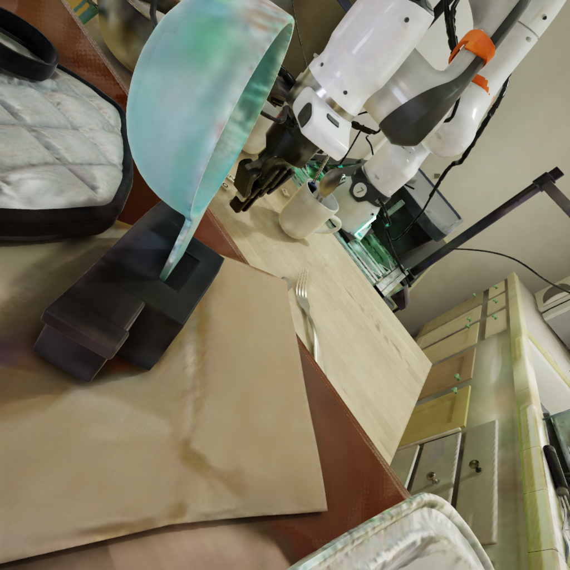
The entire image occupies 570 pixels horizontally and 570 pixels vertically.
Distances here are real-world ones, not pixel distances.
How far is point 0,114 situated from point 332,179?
1.422ft

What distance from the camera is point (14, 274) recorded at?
6.24 inches

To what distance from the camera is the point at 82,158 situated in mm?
200

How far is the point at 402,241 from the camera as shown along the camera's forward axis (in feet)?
3.531

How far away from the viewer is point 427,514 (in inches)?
6.31

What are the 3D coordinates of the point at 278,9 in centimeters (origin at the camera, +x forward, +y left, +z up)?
(9.4, 0.2, 7.7)

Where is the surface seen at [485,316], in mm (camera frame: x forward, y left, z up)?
(2047, -1220, -192)

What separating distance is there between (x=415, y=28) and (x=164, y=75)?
1.319 ft

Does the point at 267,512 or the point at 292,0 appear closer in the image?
the point at 267,512

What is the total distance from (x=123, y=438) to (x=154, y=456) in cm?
1.6

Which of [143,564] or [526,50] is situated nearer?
[143,564]

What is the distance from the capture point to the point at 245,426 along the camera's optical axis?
18.9cm

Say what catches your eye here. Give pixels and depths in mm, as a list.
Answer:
- spoon (333, 177): 537 mm
- blue scoop (227, 52): 83 mm
- black handle (550, 454): 823 mm
- silver fork (302, 300): 576 mm

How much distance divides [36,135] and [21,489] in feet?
0.576

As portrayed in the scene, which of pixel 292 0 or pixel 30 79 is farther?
pixel 292 0

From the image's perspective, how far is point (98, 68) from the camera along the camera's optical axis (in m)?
0.300

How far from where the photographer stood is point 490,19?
0.444 m

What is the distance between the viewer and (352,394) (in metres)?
0.524
